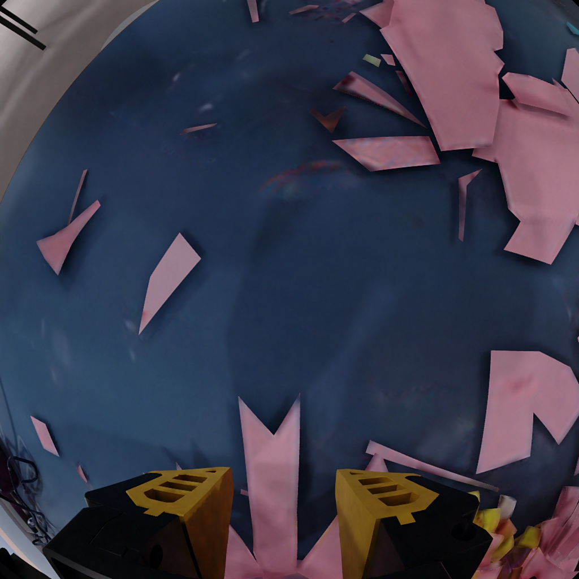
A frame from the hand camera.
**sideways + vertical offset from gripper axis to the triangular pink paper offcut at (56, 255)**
12.4 cm left / 10.3 cm up

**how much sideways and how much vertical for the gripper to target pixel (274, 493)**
0.5 cm left / 1.0 cm down

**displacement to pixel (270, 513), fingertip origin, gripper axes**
0.7 cm left / 2.4 cm down / 0.6 cm forward

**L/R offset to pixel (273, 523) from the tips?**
0.6 cm left

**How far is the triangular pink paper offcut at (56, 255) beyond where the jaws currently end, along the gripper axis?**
around 0.8 cm

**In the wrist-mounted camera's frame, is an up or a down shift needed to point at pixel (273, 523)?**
down

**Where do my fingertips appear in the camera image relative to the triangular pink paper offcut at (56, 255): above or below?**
below

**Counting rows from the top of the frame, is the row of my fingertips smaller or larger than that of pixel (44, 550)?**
smaller

